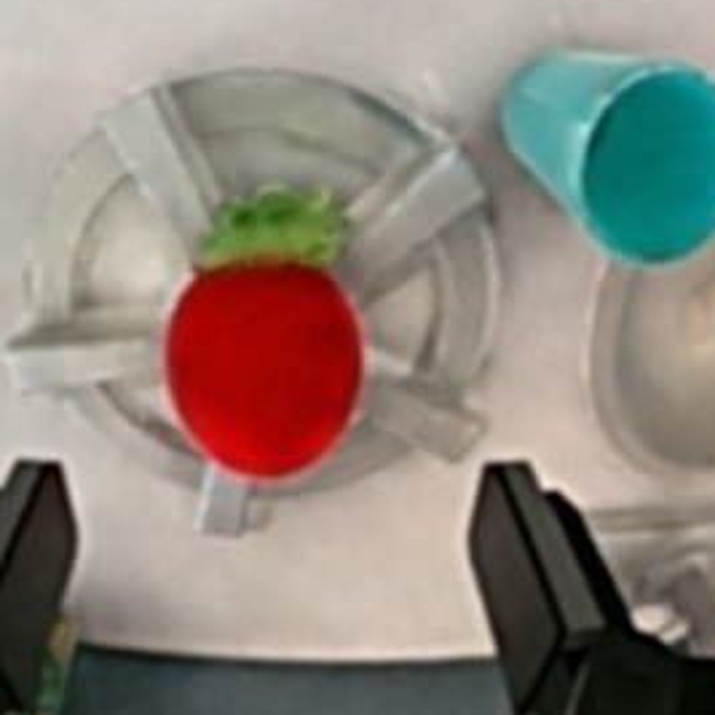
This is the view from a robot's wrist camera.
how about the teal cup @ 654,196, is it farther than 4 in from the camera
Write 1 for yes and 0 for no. 1
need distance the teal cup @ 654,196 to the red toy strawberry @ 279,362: Approximately 3.7 in.
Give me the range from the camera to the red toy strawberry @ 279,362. Approximately 5.2 in.
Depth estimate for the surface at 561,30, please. Approximately 6.0 in.
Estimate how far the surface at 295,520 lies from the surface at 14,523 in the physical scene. Approximately 5.8 in.
